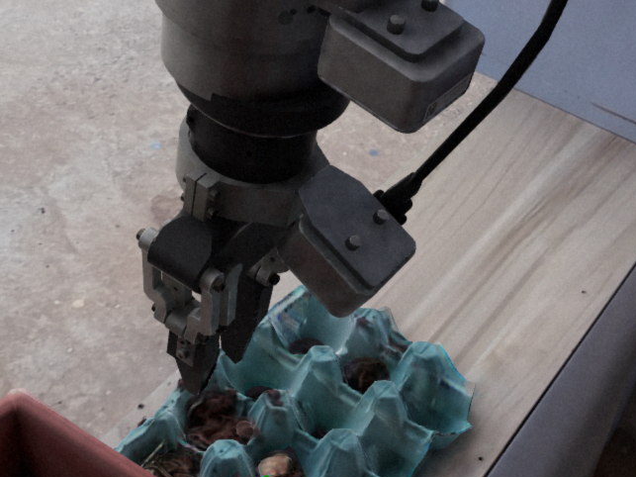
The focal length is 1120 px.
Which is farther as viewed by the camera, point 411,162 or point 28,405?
point 411,162

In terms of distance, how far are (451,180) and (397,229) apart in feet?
1.623

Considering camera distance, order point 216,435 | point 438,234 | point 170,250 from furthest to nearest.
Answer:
1. point 438,234
2. point 216,435
3. point 170,250

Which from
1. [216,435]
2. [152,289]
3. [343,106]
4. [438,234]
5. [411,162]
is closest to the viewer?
[343,106]

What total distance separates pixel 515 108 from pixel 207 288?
2.116ft

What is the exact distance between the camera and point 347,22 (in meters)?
0.365

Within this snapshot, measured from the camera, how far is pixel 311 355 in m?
0.713

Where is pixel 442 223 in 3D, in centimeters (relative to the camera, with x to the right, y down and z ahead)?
(10.0, -1.3, 89.7)

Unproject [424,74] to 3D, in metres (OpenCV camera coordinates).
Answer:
(0.034, -0.052, 0.356)

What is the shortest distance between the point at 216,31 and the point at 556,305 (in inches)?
20.54

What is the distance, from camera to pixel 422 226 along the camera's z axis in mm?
891

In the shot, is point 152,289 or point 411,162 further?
point 411,162

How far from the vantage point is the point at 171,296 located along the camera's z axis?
0.489m

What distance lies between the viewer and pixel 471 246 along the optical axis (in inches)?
34.60

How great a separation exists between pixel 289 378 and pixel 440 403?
0.101 metres

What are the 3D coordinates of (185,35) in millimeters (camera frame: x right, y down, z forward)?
(-45, -70, 395)

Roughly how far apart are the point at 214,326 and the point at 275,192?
0.238 ft

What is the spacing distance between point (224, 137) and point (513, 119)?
2.102 feet

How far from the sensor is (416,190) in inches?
17.92

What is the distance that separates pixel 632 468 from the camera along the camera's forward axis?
4.487 feet

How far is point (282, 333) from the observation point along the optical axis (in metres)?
0.757

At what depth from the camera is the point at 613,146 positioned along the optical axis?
3.312 ft

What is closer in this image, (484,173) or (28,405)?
(28,405)
